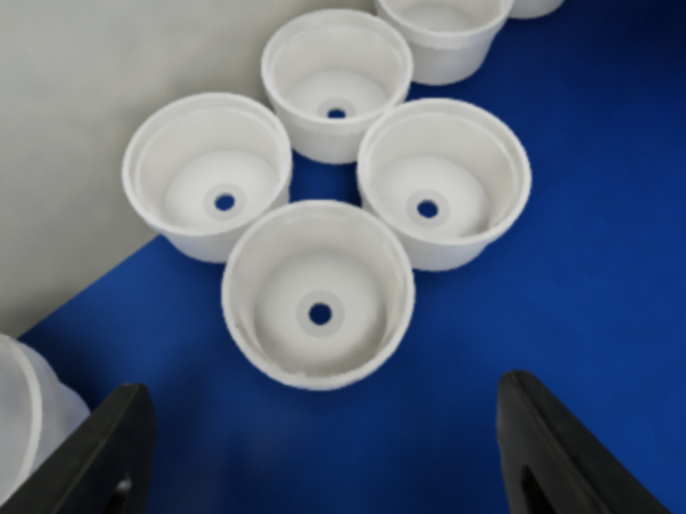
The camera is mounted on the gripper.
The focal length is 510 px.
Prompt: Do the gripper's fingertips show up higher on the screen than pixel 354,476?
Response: yes

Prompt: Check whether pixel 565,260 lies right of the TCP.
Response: yes

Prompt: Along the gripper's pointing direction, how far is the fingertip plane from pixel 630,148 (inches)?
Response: roughly 4.1 in

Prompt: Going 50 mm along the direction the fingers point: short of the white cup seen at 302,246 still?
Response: yes

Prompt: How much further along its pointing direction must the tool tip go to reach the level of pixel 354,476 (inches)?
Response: roughly 0.5 in

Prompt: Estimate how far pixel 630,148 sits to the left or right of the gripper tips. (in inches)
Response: 4.5 in right

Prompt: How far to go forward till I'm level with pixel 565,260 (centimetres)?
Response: roughly 6.6 cm

